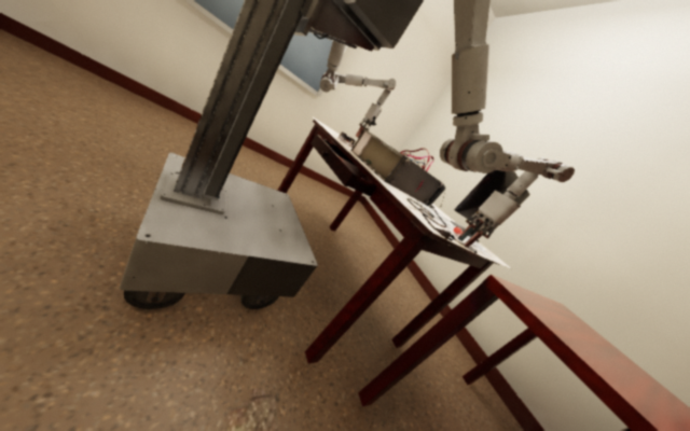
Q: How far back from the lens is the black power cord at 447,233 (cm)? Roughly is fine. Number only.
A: 71
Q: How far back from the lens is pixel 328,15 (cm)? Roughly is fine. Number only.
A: 62
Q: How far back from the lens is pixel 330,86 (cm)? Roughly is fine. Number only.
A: 120
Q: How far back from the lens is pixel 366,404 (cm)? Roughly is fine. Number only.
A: 96
